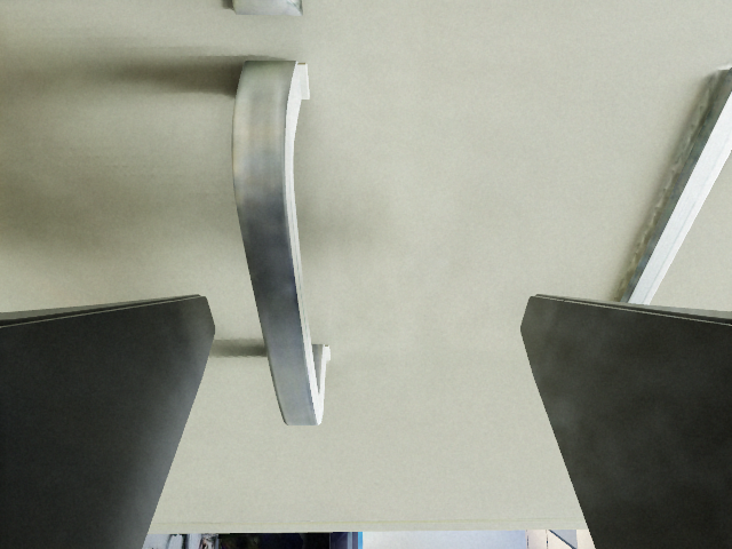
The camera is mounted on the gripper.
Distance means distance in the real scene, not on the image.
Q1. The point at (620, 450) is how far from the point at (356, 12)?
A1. 8.7 cm.

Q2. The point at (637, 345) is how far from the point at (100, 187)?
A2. 11.6 cm.

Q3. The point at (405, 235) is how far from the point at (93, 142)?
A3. 7.4 cm.

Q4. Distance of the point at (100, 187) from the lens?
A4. 12.2 cm.

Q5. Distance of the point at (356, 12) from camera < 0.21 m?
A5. Yes.

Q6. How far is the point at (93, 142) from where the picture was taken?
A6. 11.4 cm.

